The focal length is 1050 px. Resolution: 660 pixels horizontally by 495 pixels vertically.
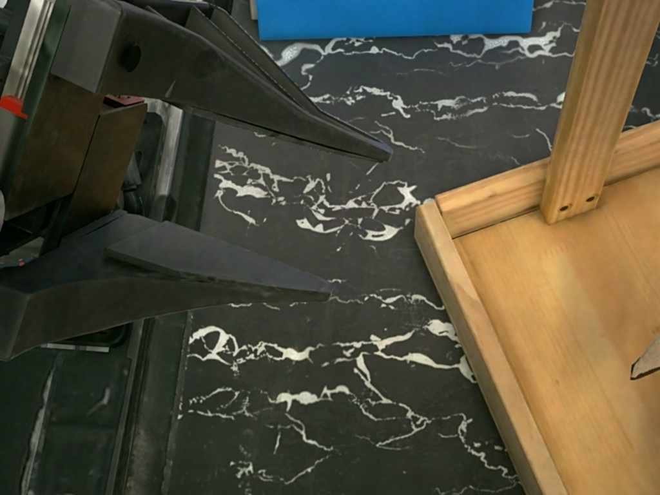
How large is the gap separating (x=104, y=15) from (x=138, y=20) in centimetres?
1.1

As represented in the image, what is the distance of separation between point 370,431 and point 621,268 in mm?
221

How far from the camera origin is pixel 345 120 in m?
0.845

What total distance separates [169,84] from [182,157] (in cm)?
57.7

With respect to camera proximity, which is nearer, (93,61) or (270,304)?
(93,61)

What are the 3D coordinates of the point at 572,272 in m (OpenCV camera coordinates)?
(0.179, 0.019, 0.773)

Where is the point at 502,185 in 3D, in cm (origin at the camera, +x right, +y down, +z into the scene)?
(12.4, -4.5, 75.5)

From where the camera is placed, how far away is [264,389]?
75.4 cm

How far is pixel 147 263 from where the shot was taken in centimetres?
31.4

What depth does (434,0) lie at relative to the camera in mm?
851

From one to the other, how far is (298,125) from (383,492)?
0.457 m

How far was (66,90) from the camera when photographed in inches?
10.59

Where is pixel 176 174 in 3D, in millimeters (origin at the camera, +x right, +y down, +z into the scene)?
(-124, -59, 844)

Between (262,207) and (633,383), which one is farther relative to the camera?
(262,207)

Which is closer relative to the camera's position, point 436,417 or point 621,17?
point 621,17

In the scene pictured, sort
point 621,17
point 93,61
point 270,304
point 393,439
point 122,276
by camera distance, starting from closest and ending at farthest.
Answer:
point 93,61
point 122,276
point 621,17
point 393,439
point 270,304

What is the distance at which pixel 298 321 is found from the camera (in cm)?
77.5

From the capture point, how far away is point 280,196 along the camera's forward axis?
82.0 cm

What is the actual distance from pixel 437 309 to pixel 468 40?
24.2 cm

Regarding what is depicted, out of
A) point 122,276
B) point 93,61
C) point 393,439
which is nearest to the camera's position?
point 93,61

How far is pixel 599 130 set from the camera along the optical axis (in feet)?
2.209

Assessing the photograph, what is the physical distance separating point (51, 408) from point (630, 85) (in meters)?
0.459

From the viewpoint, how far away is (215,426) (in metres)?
0.745
